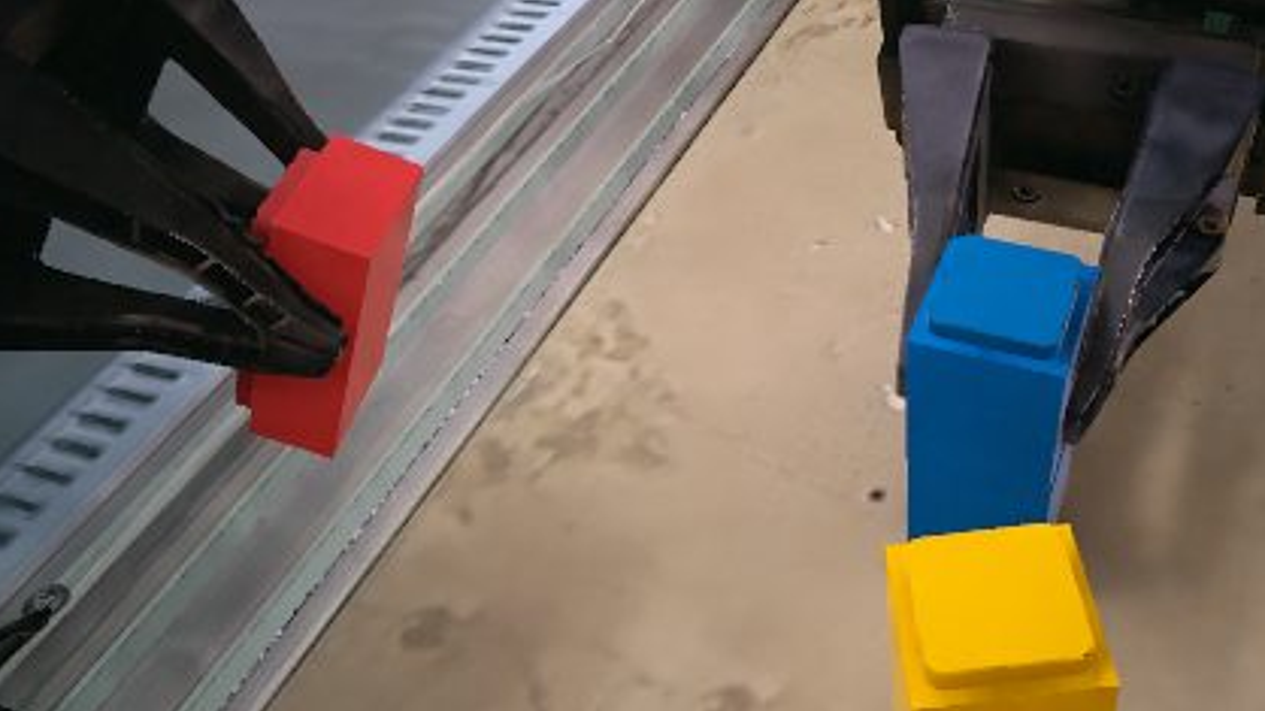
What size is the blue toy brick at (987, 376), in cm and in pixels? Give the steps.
Actual span ~ 5.2 cm
Edges: (967, 474), (1015, 242)
Apparent span = sqrt((1015 - 967)**2 + (474 - 242)**2) = 237 px
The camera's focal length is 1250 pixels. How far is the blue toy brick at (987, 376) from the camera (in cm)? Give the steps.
Depth = focal length * actual span / apparent span = 1250 * 5.2 / 237 = 27.4 cm
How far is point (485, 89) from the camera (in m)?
0.498
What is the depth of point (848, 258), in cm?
39.7
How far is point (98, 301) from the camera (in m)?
0.249
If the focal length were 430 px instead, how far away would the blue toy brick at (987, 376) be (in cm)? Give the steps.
Depth = focal length * actual span / apparent span = 430 * 5.2 / 237 = 9.4 cm
